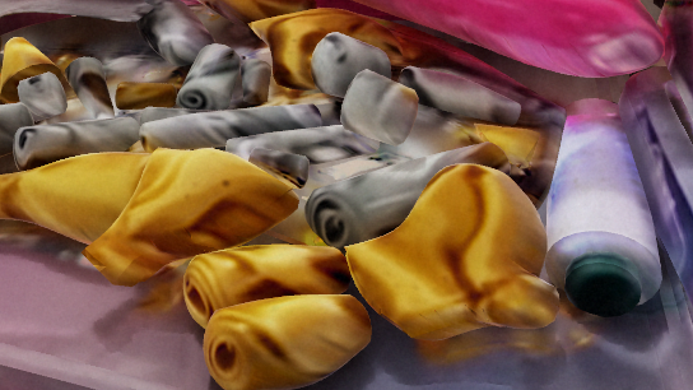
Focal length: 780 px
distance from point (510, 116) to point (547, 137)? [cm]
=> 1.1
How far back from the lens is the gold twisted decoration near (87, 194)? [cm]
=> 14.8
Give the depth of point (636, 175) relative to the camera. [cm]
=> 18.9
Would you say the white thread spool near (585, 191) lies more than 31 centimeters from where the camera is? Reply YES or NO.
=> NO
